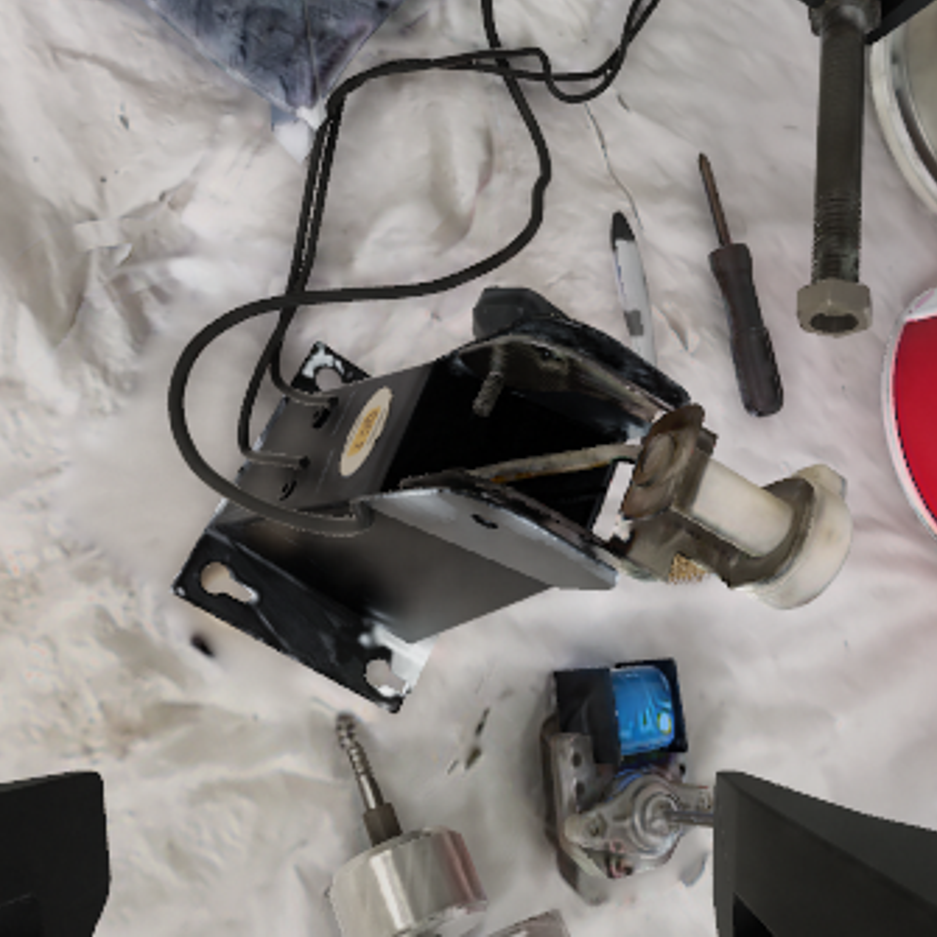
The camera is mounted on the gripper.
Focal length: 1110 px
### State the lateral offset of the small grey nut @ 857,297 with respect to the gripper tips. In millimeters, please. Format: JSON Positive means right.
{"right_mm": 61}

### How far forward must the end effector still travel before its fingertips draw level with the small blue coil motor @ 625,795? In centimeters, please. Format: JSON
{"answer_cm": 27.6}

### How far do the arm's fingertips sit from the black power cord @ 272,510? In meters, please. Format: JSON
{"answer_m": 0.225}

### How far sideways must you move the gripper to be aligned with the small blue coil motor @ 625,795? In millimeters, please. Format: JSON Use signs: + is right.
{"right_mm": 35}

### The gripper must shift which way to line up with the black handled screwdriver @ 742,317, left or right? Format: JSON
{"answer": "right"}

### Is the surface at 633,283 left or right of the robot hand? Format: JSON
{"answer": "right"}

